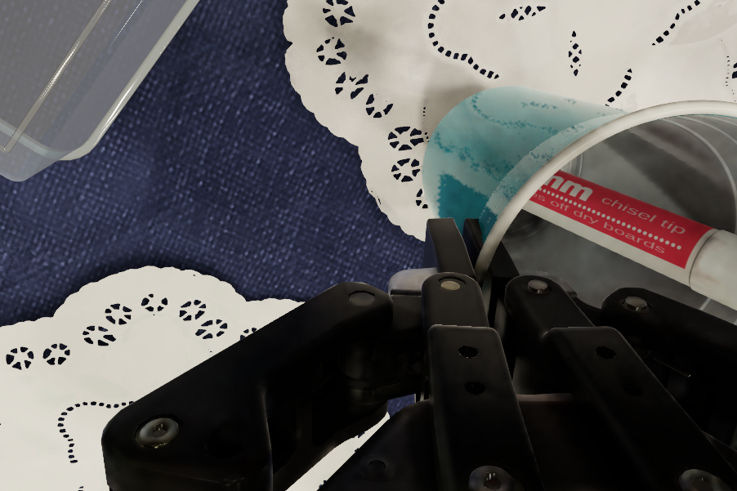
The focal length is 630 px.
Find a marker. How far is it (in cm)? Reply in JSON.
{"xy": [637, 235], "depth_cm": 18.0}
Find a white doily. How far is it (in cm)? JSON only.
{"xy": [19, 484], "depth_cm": 33.3}
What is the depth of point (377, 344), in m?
0.12
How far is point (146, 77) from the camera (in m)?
0.27
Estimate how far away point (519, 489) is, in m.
0.07
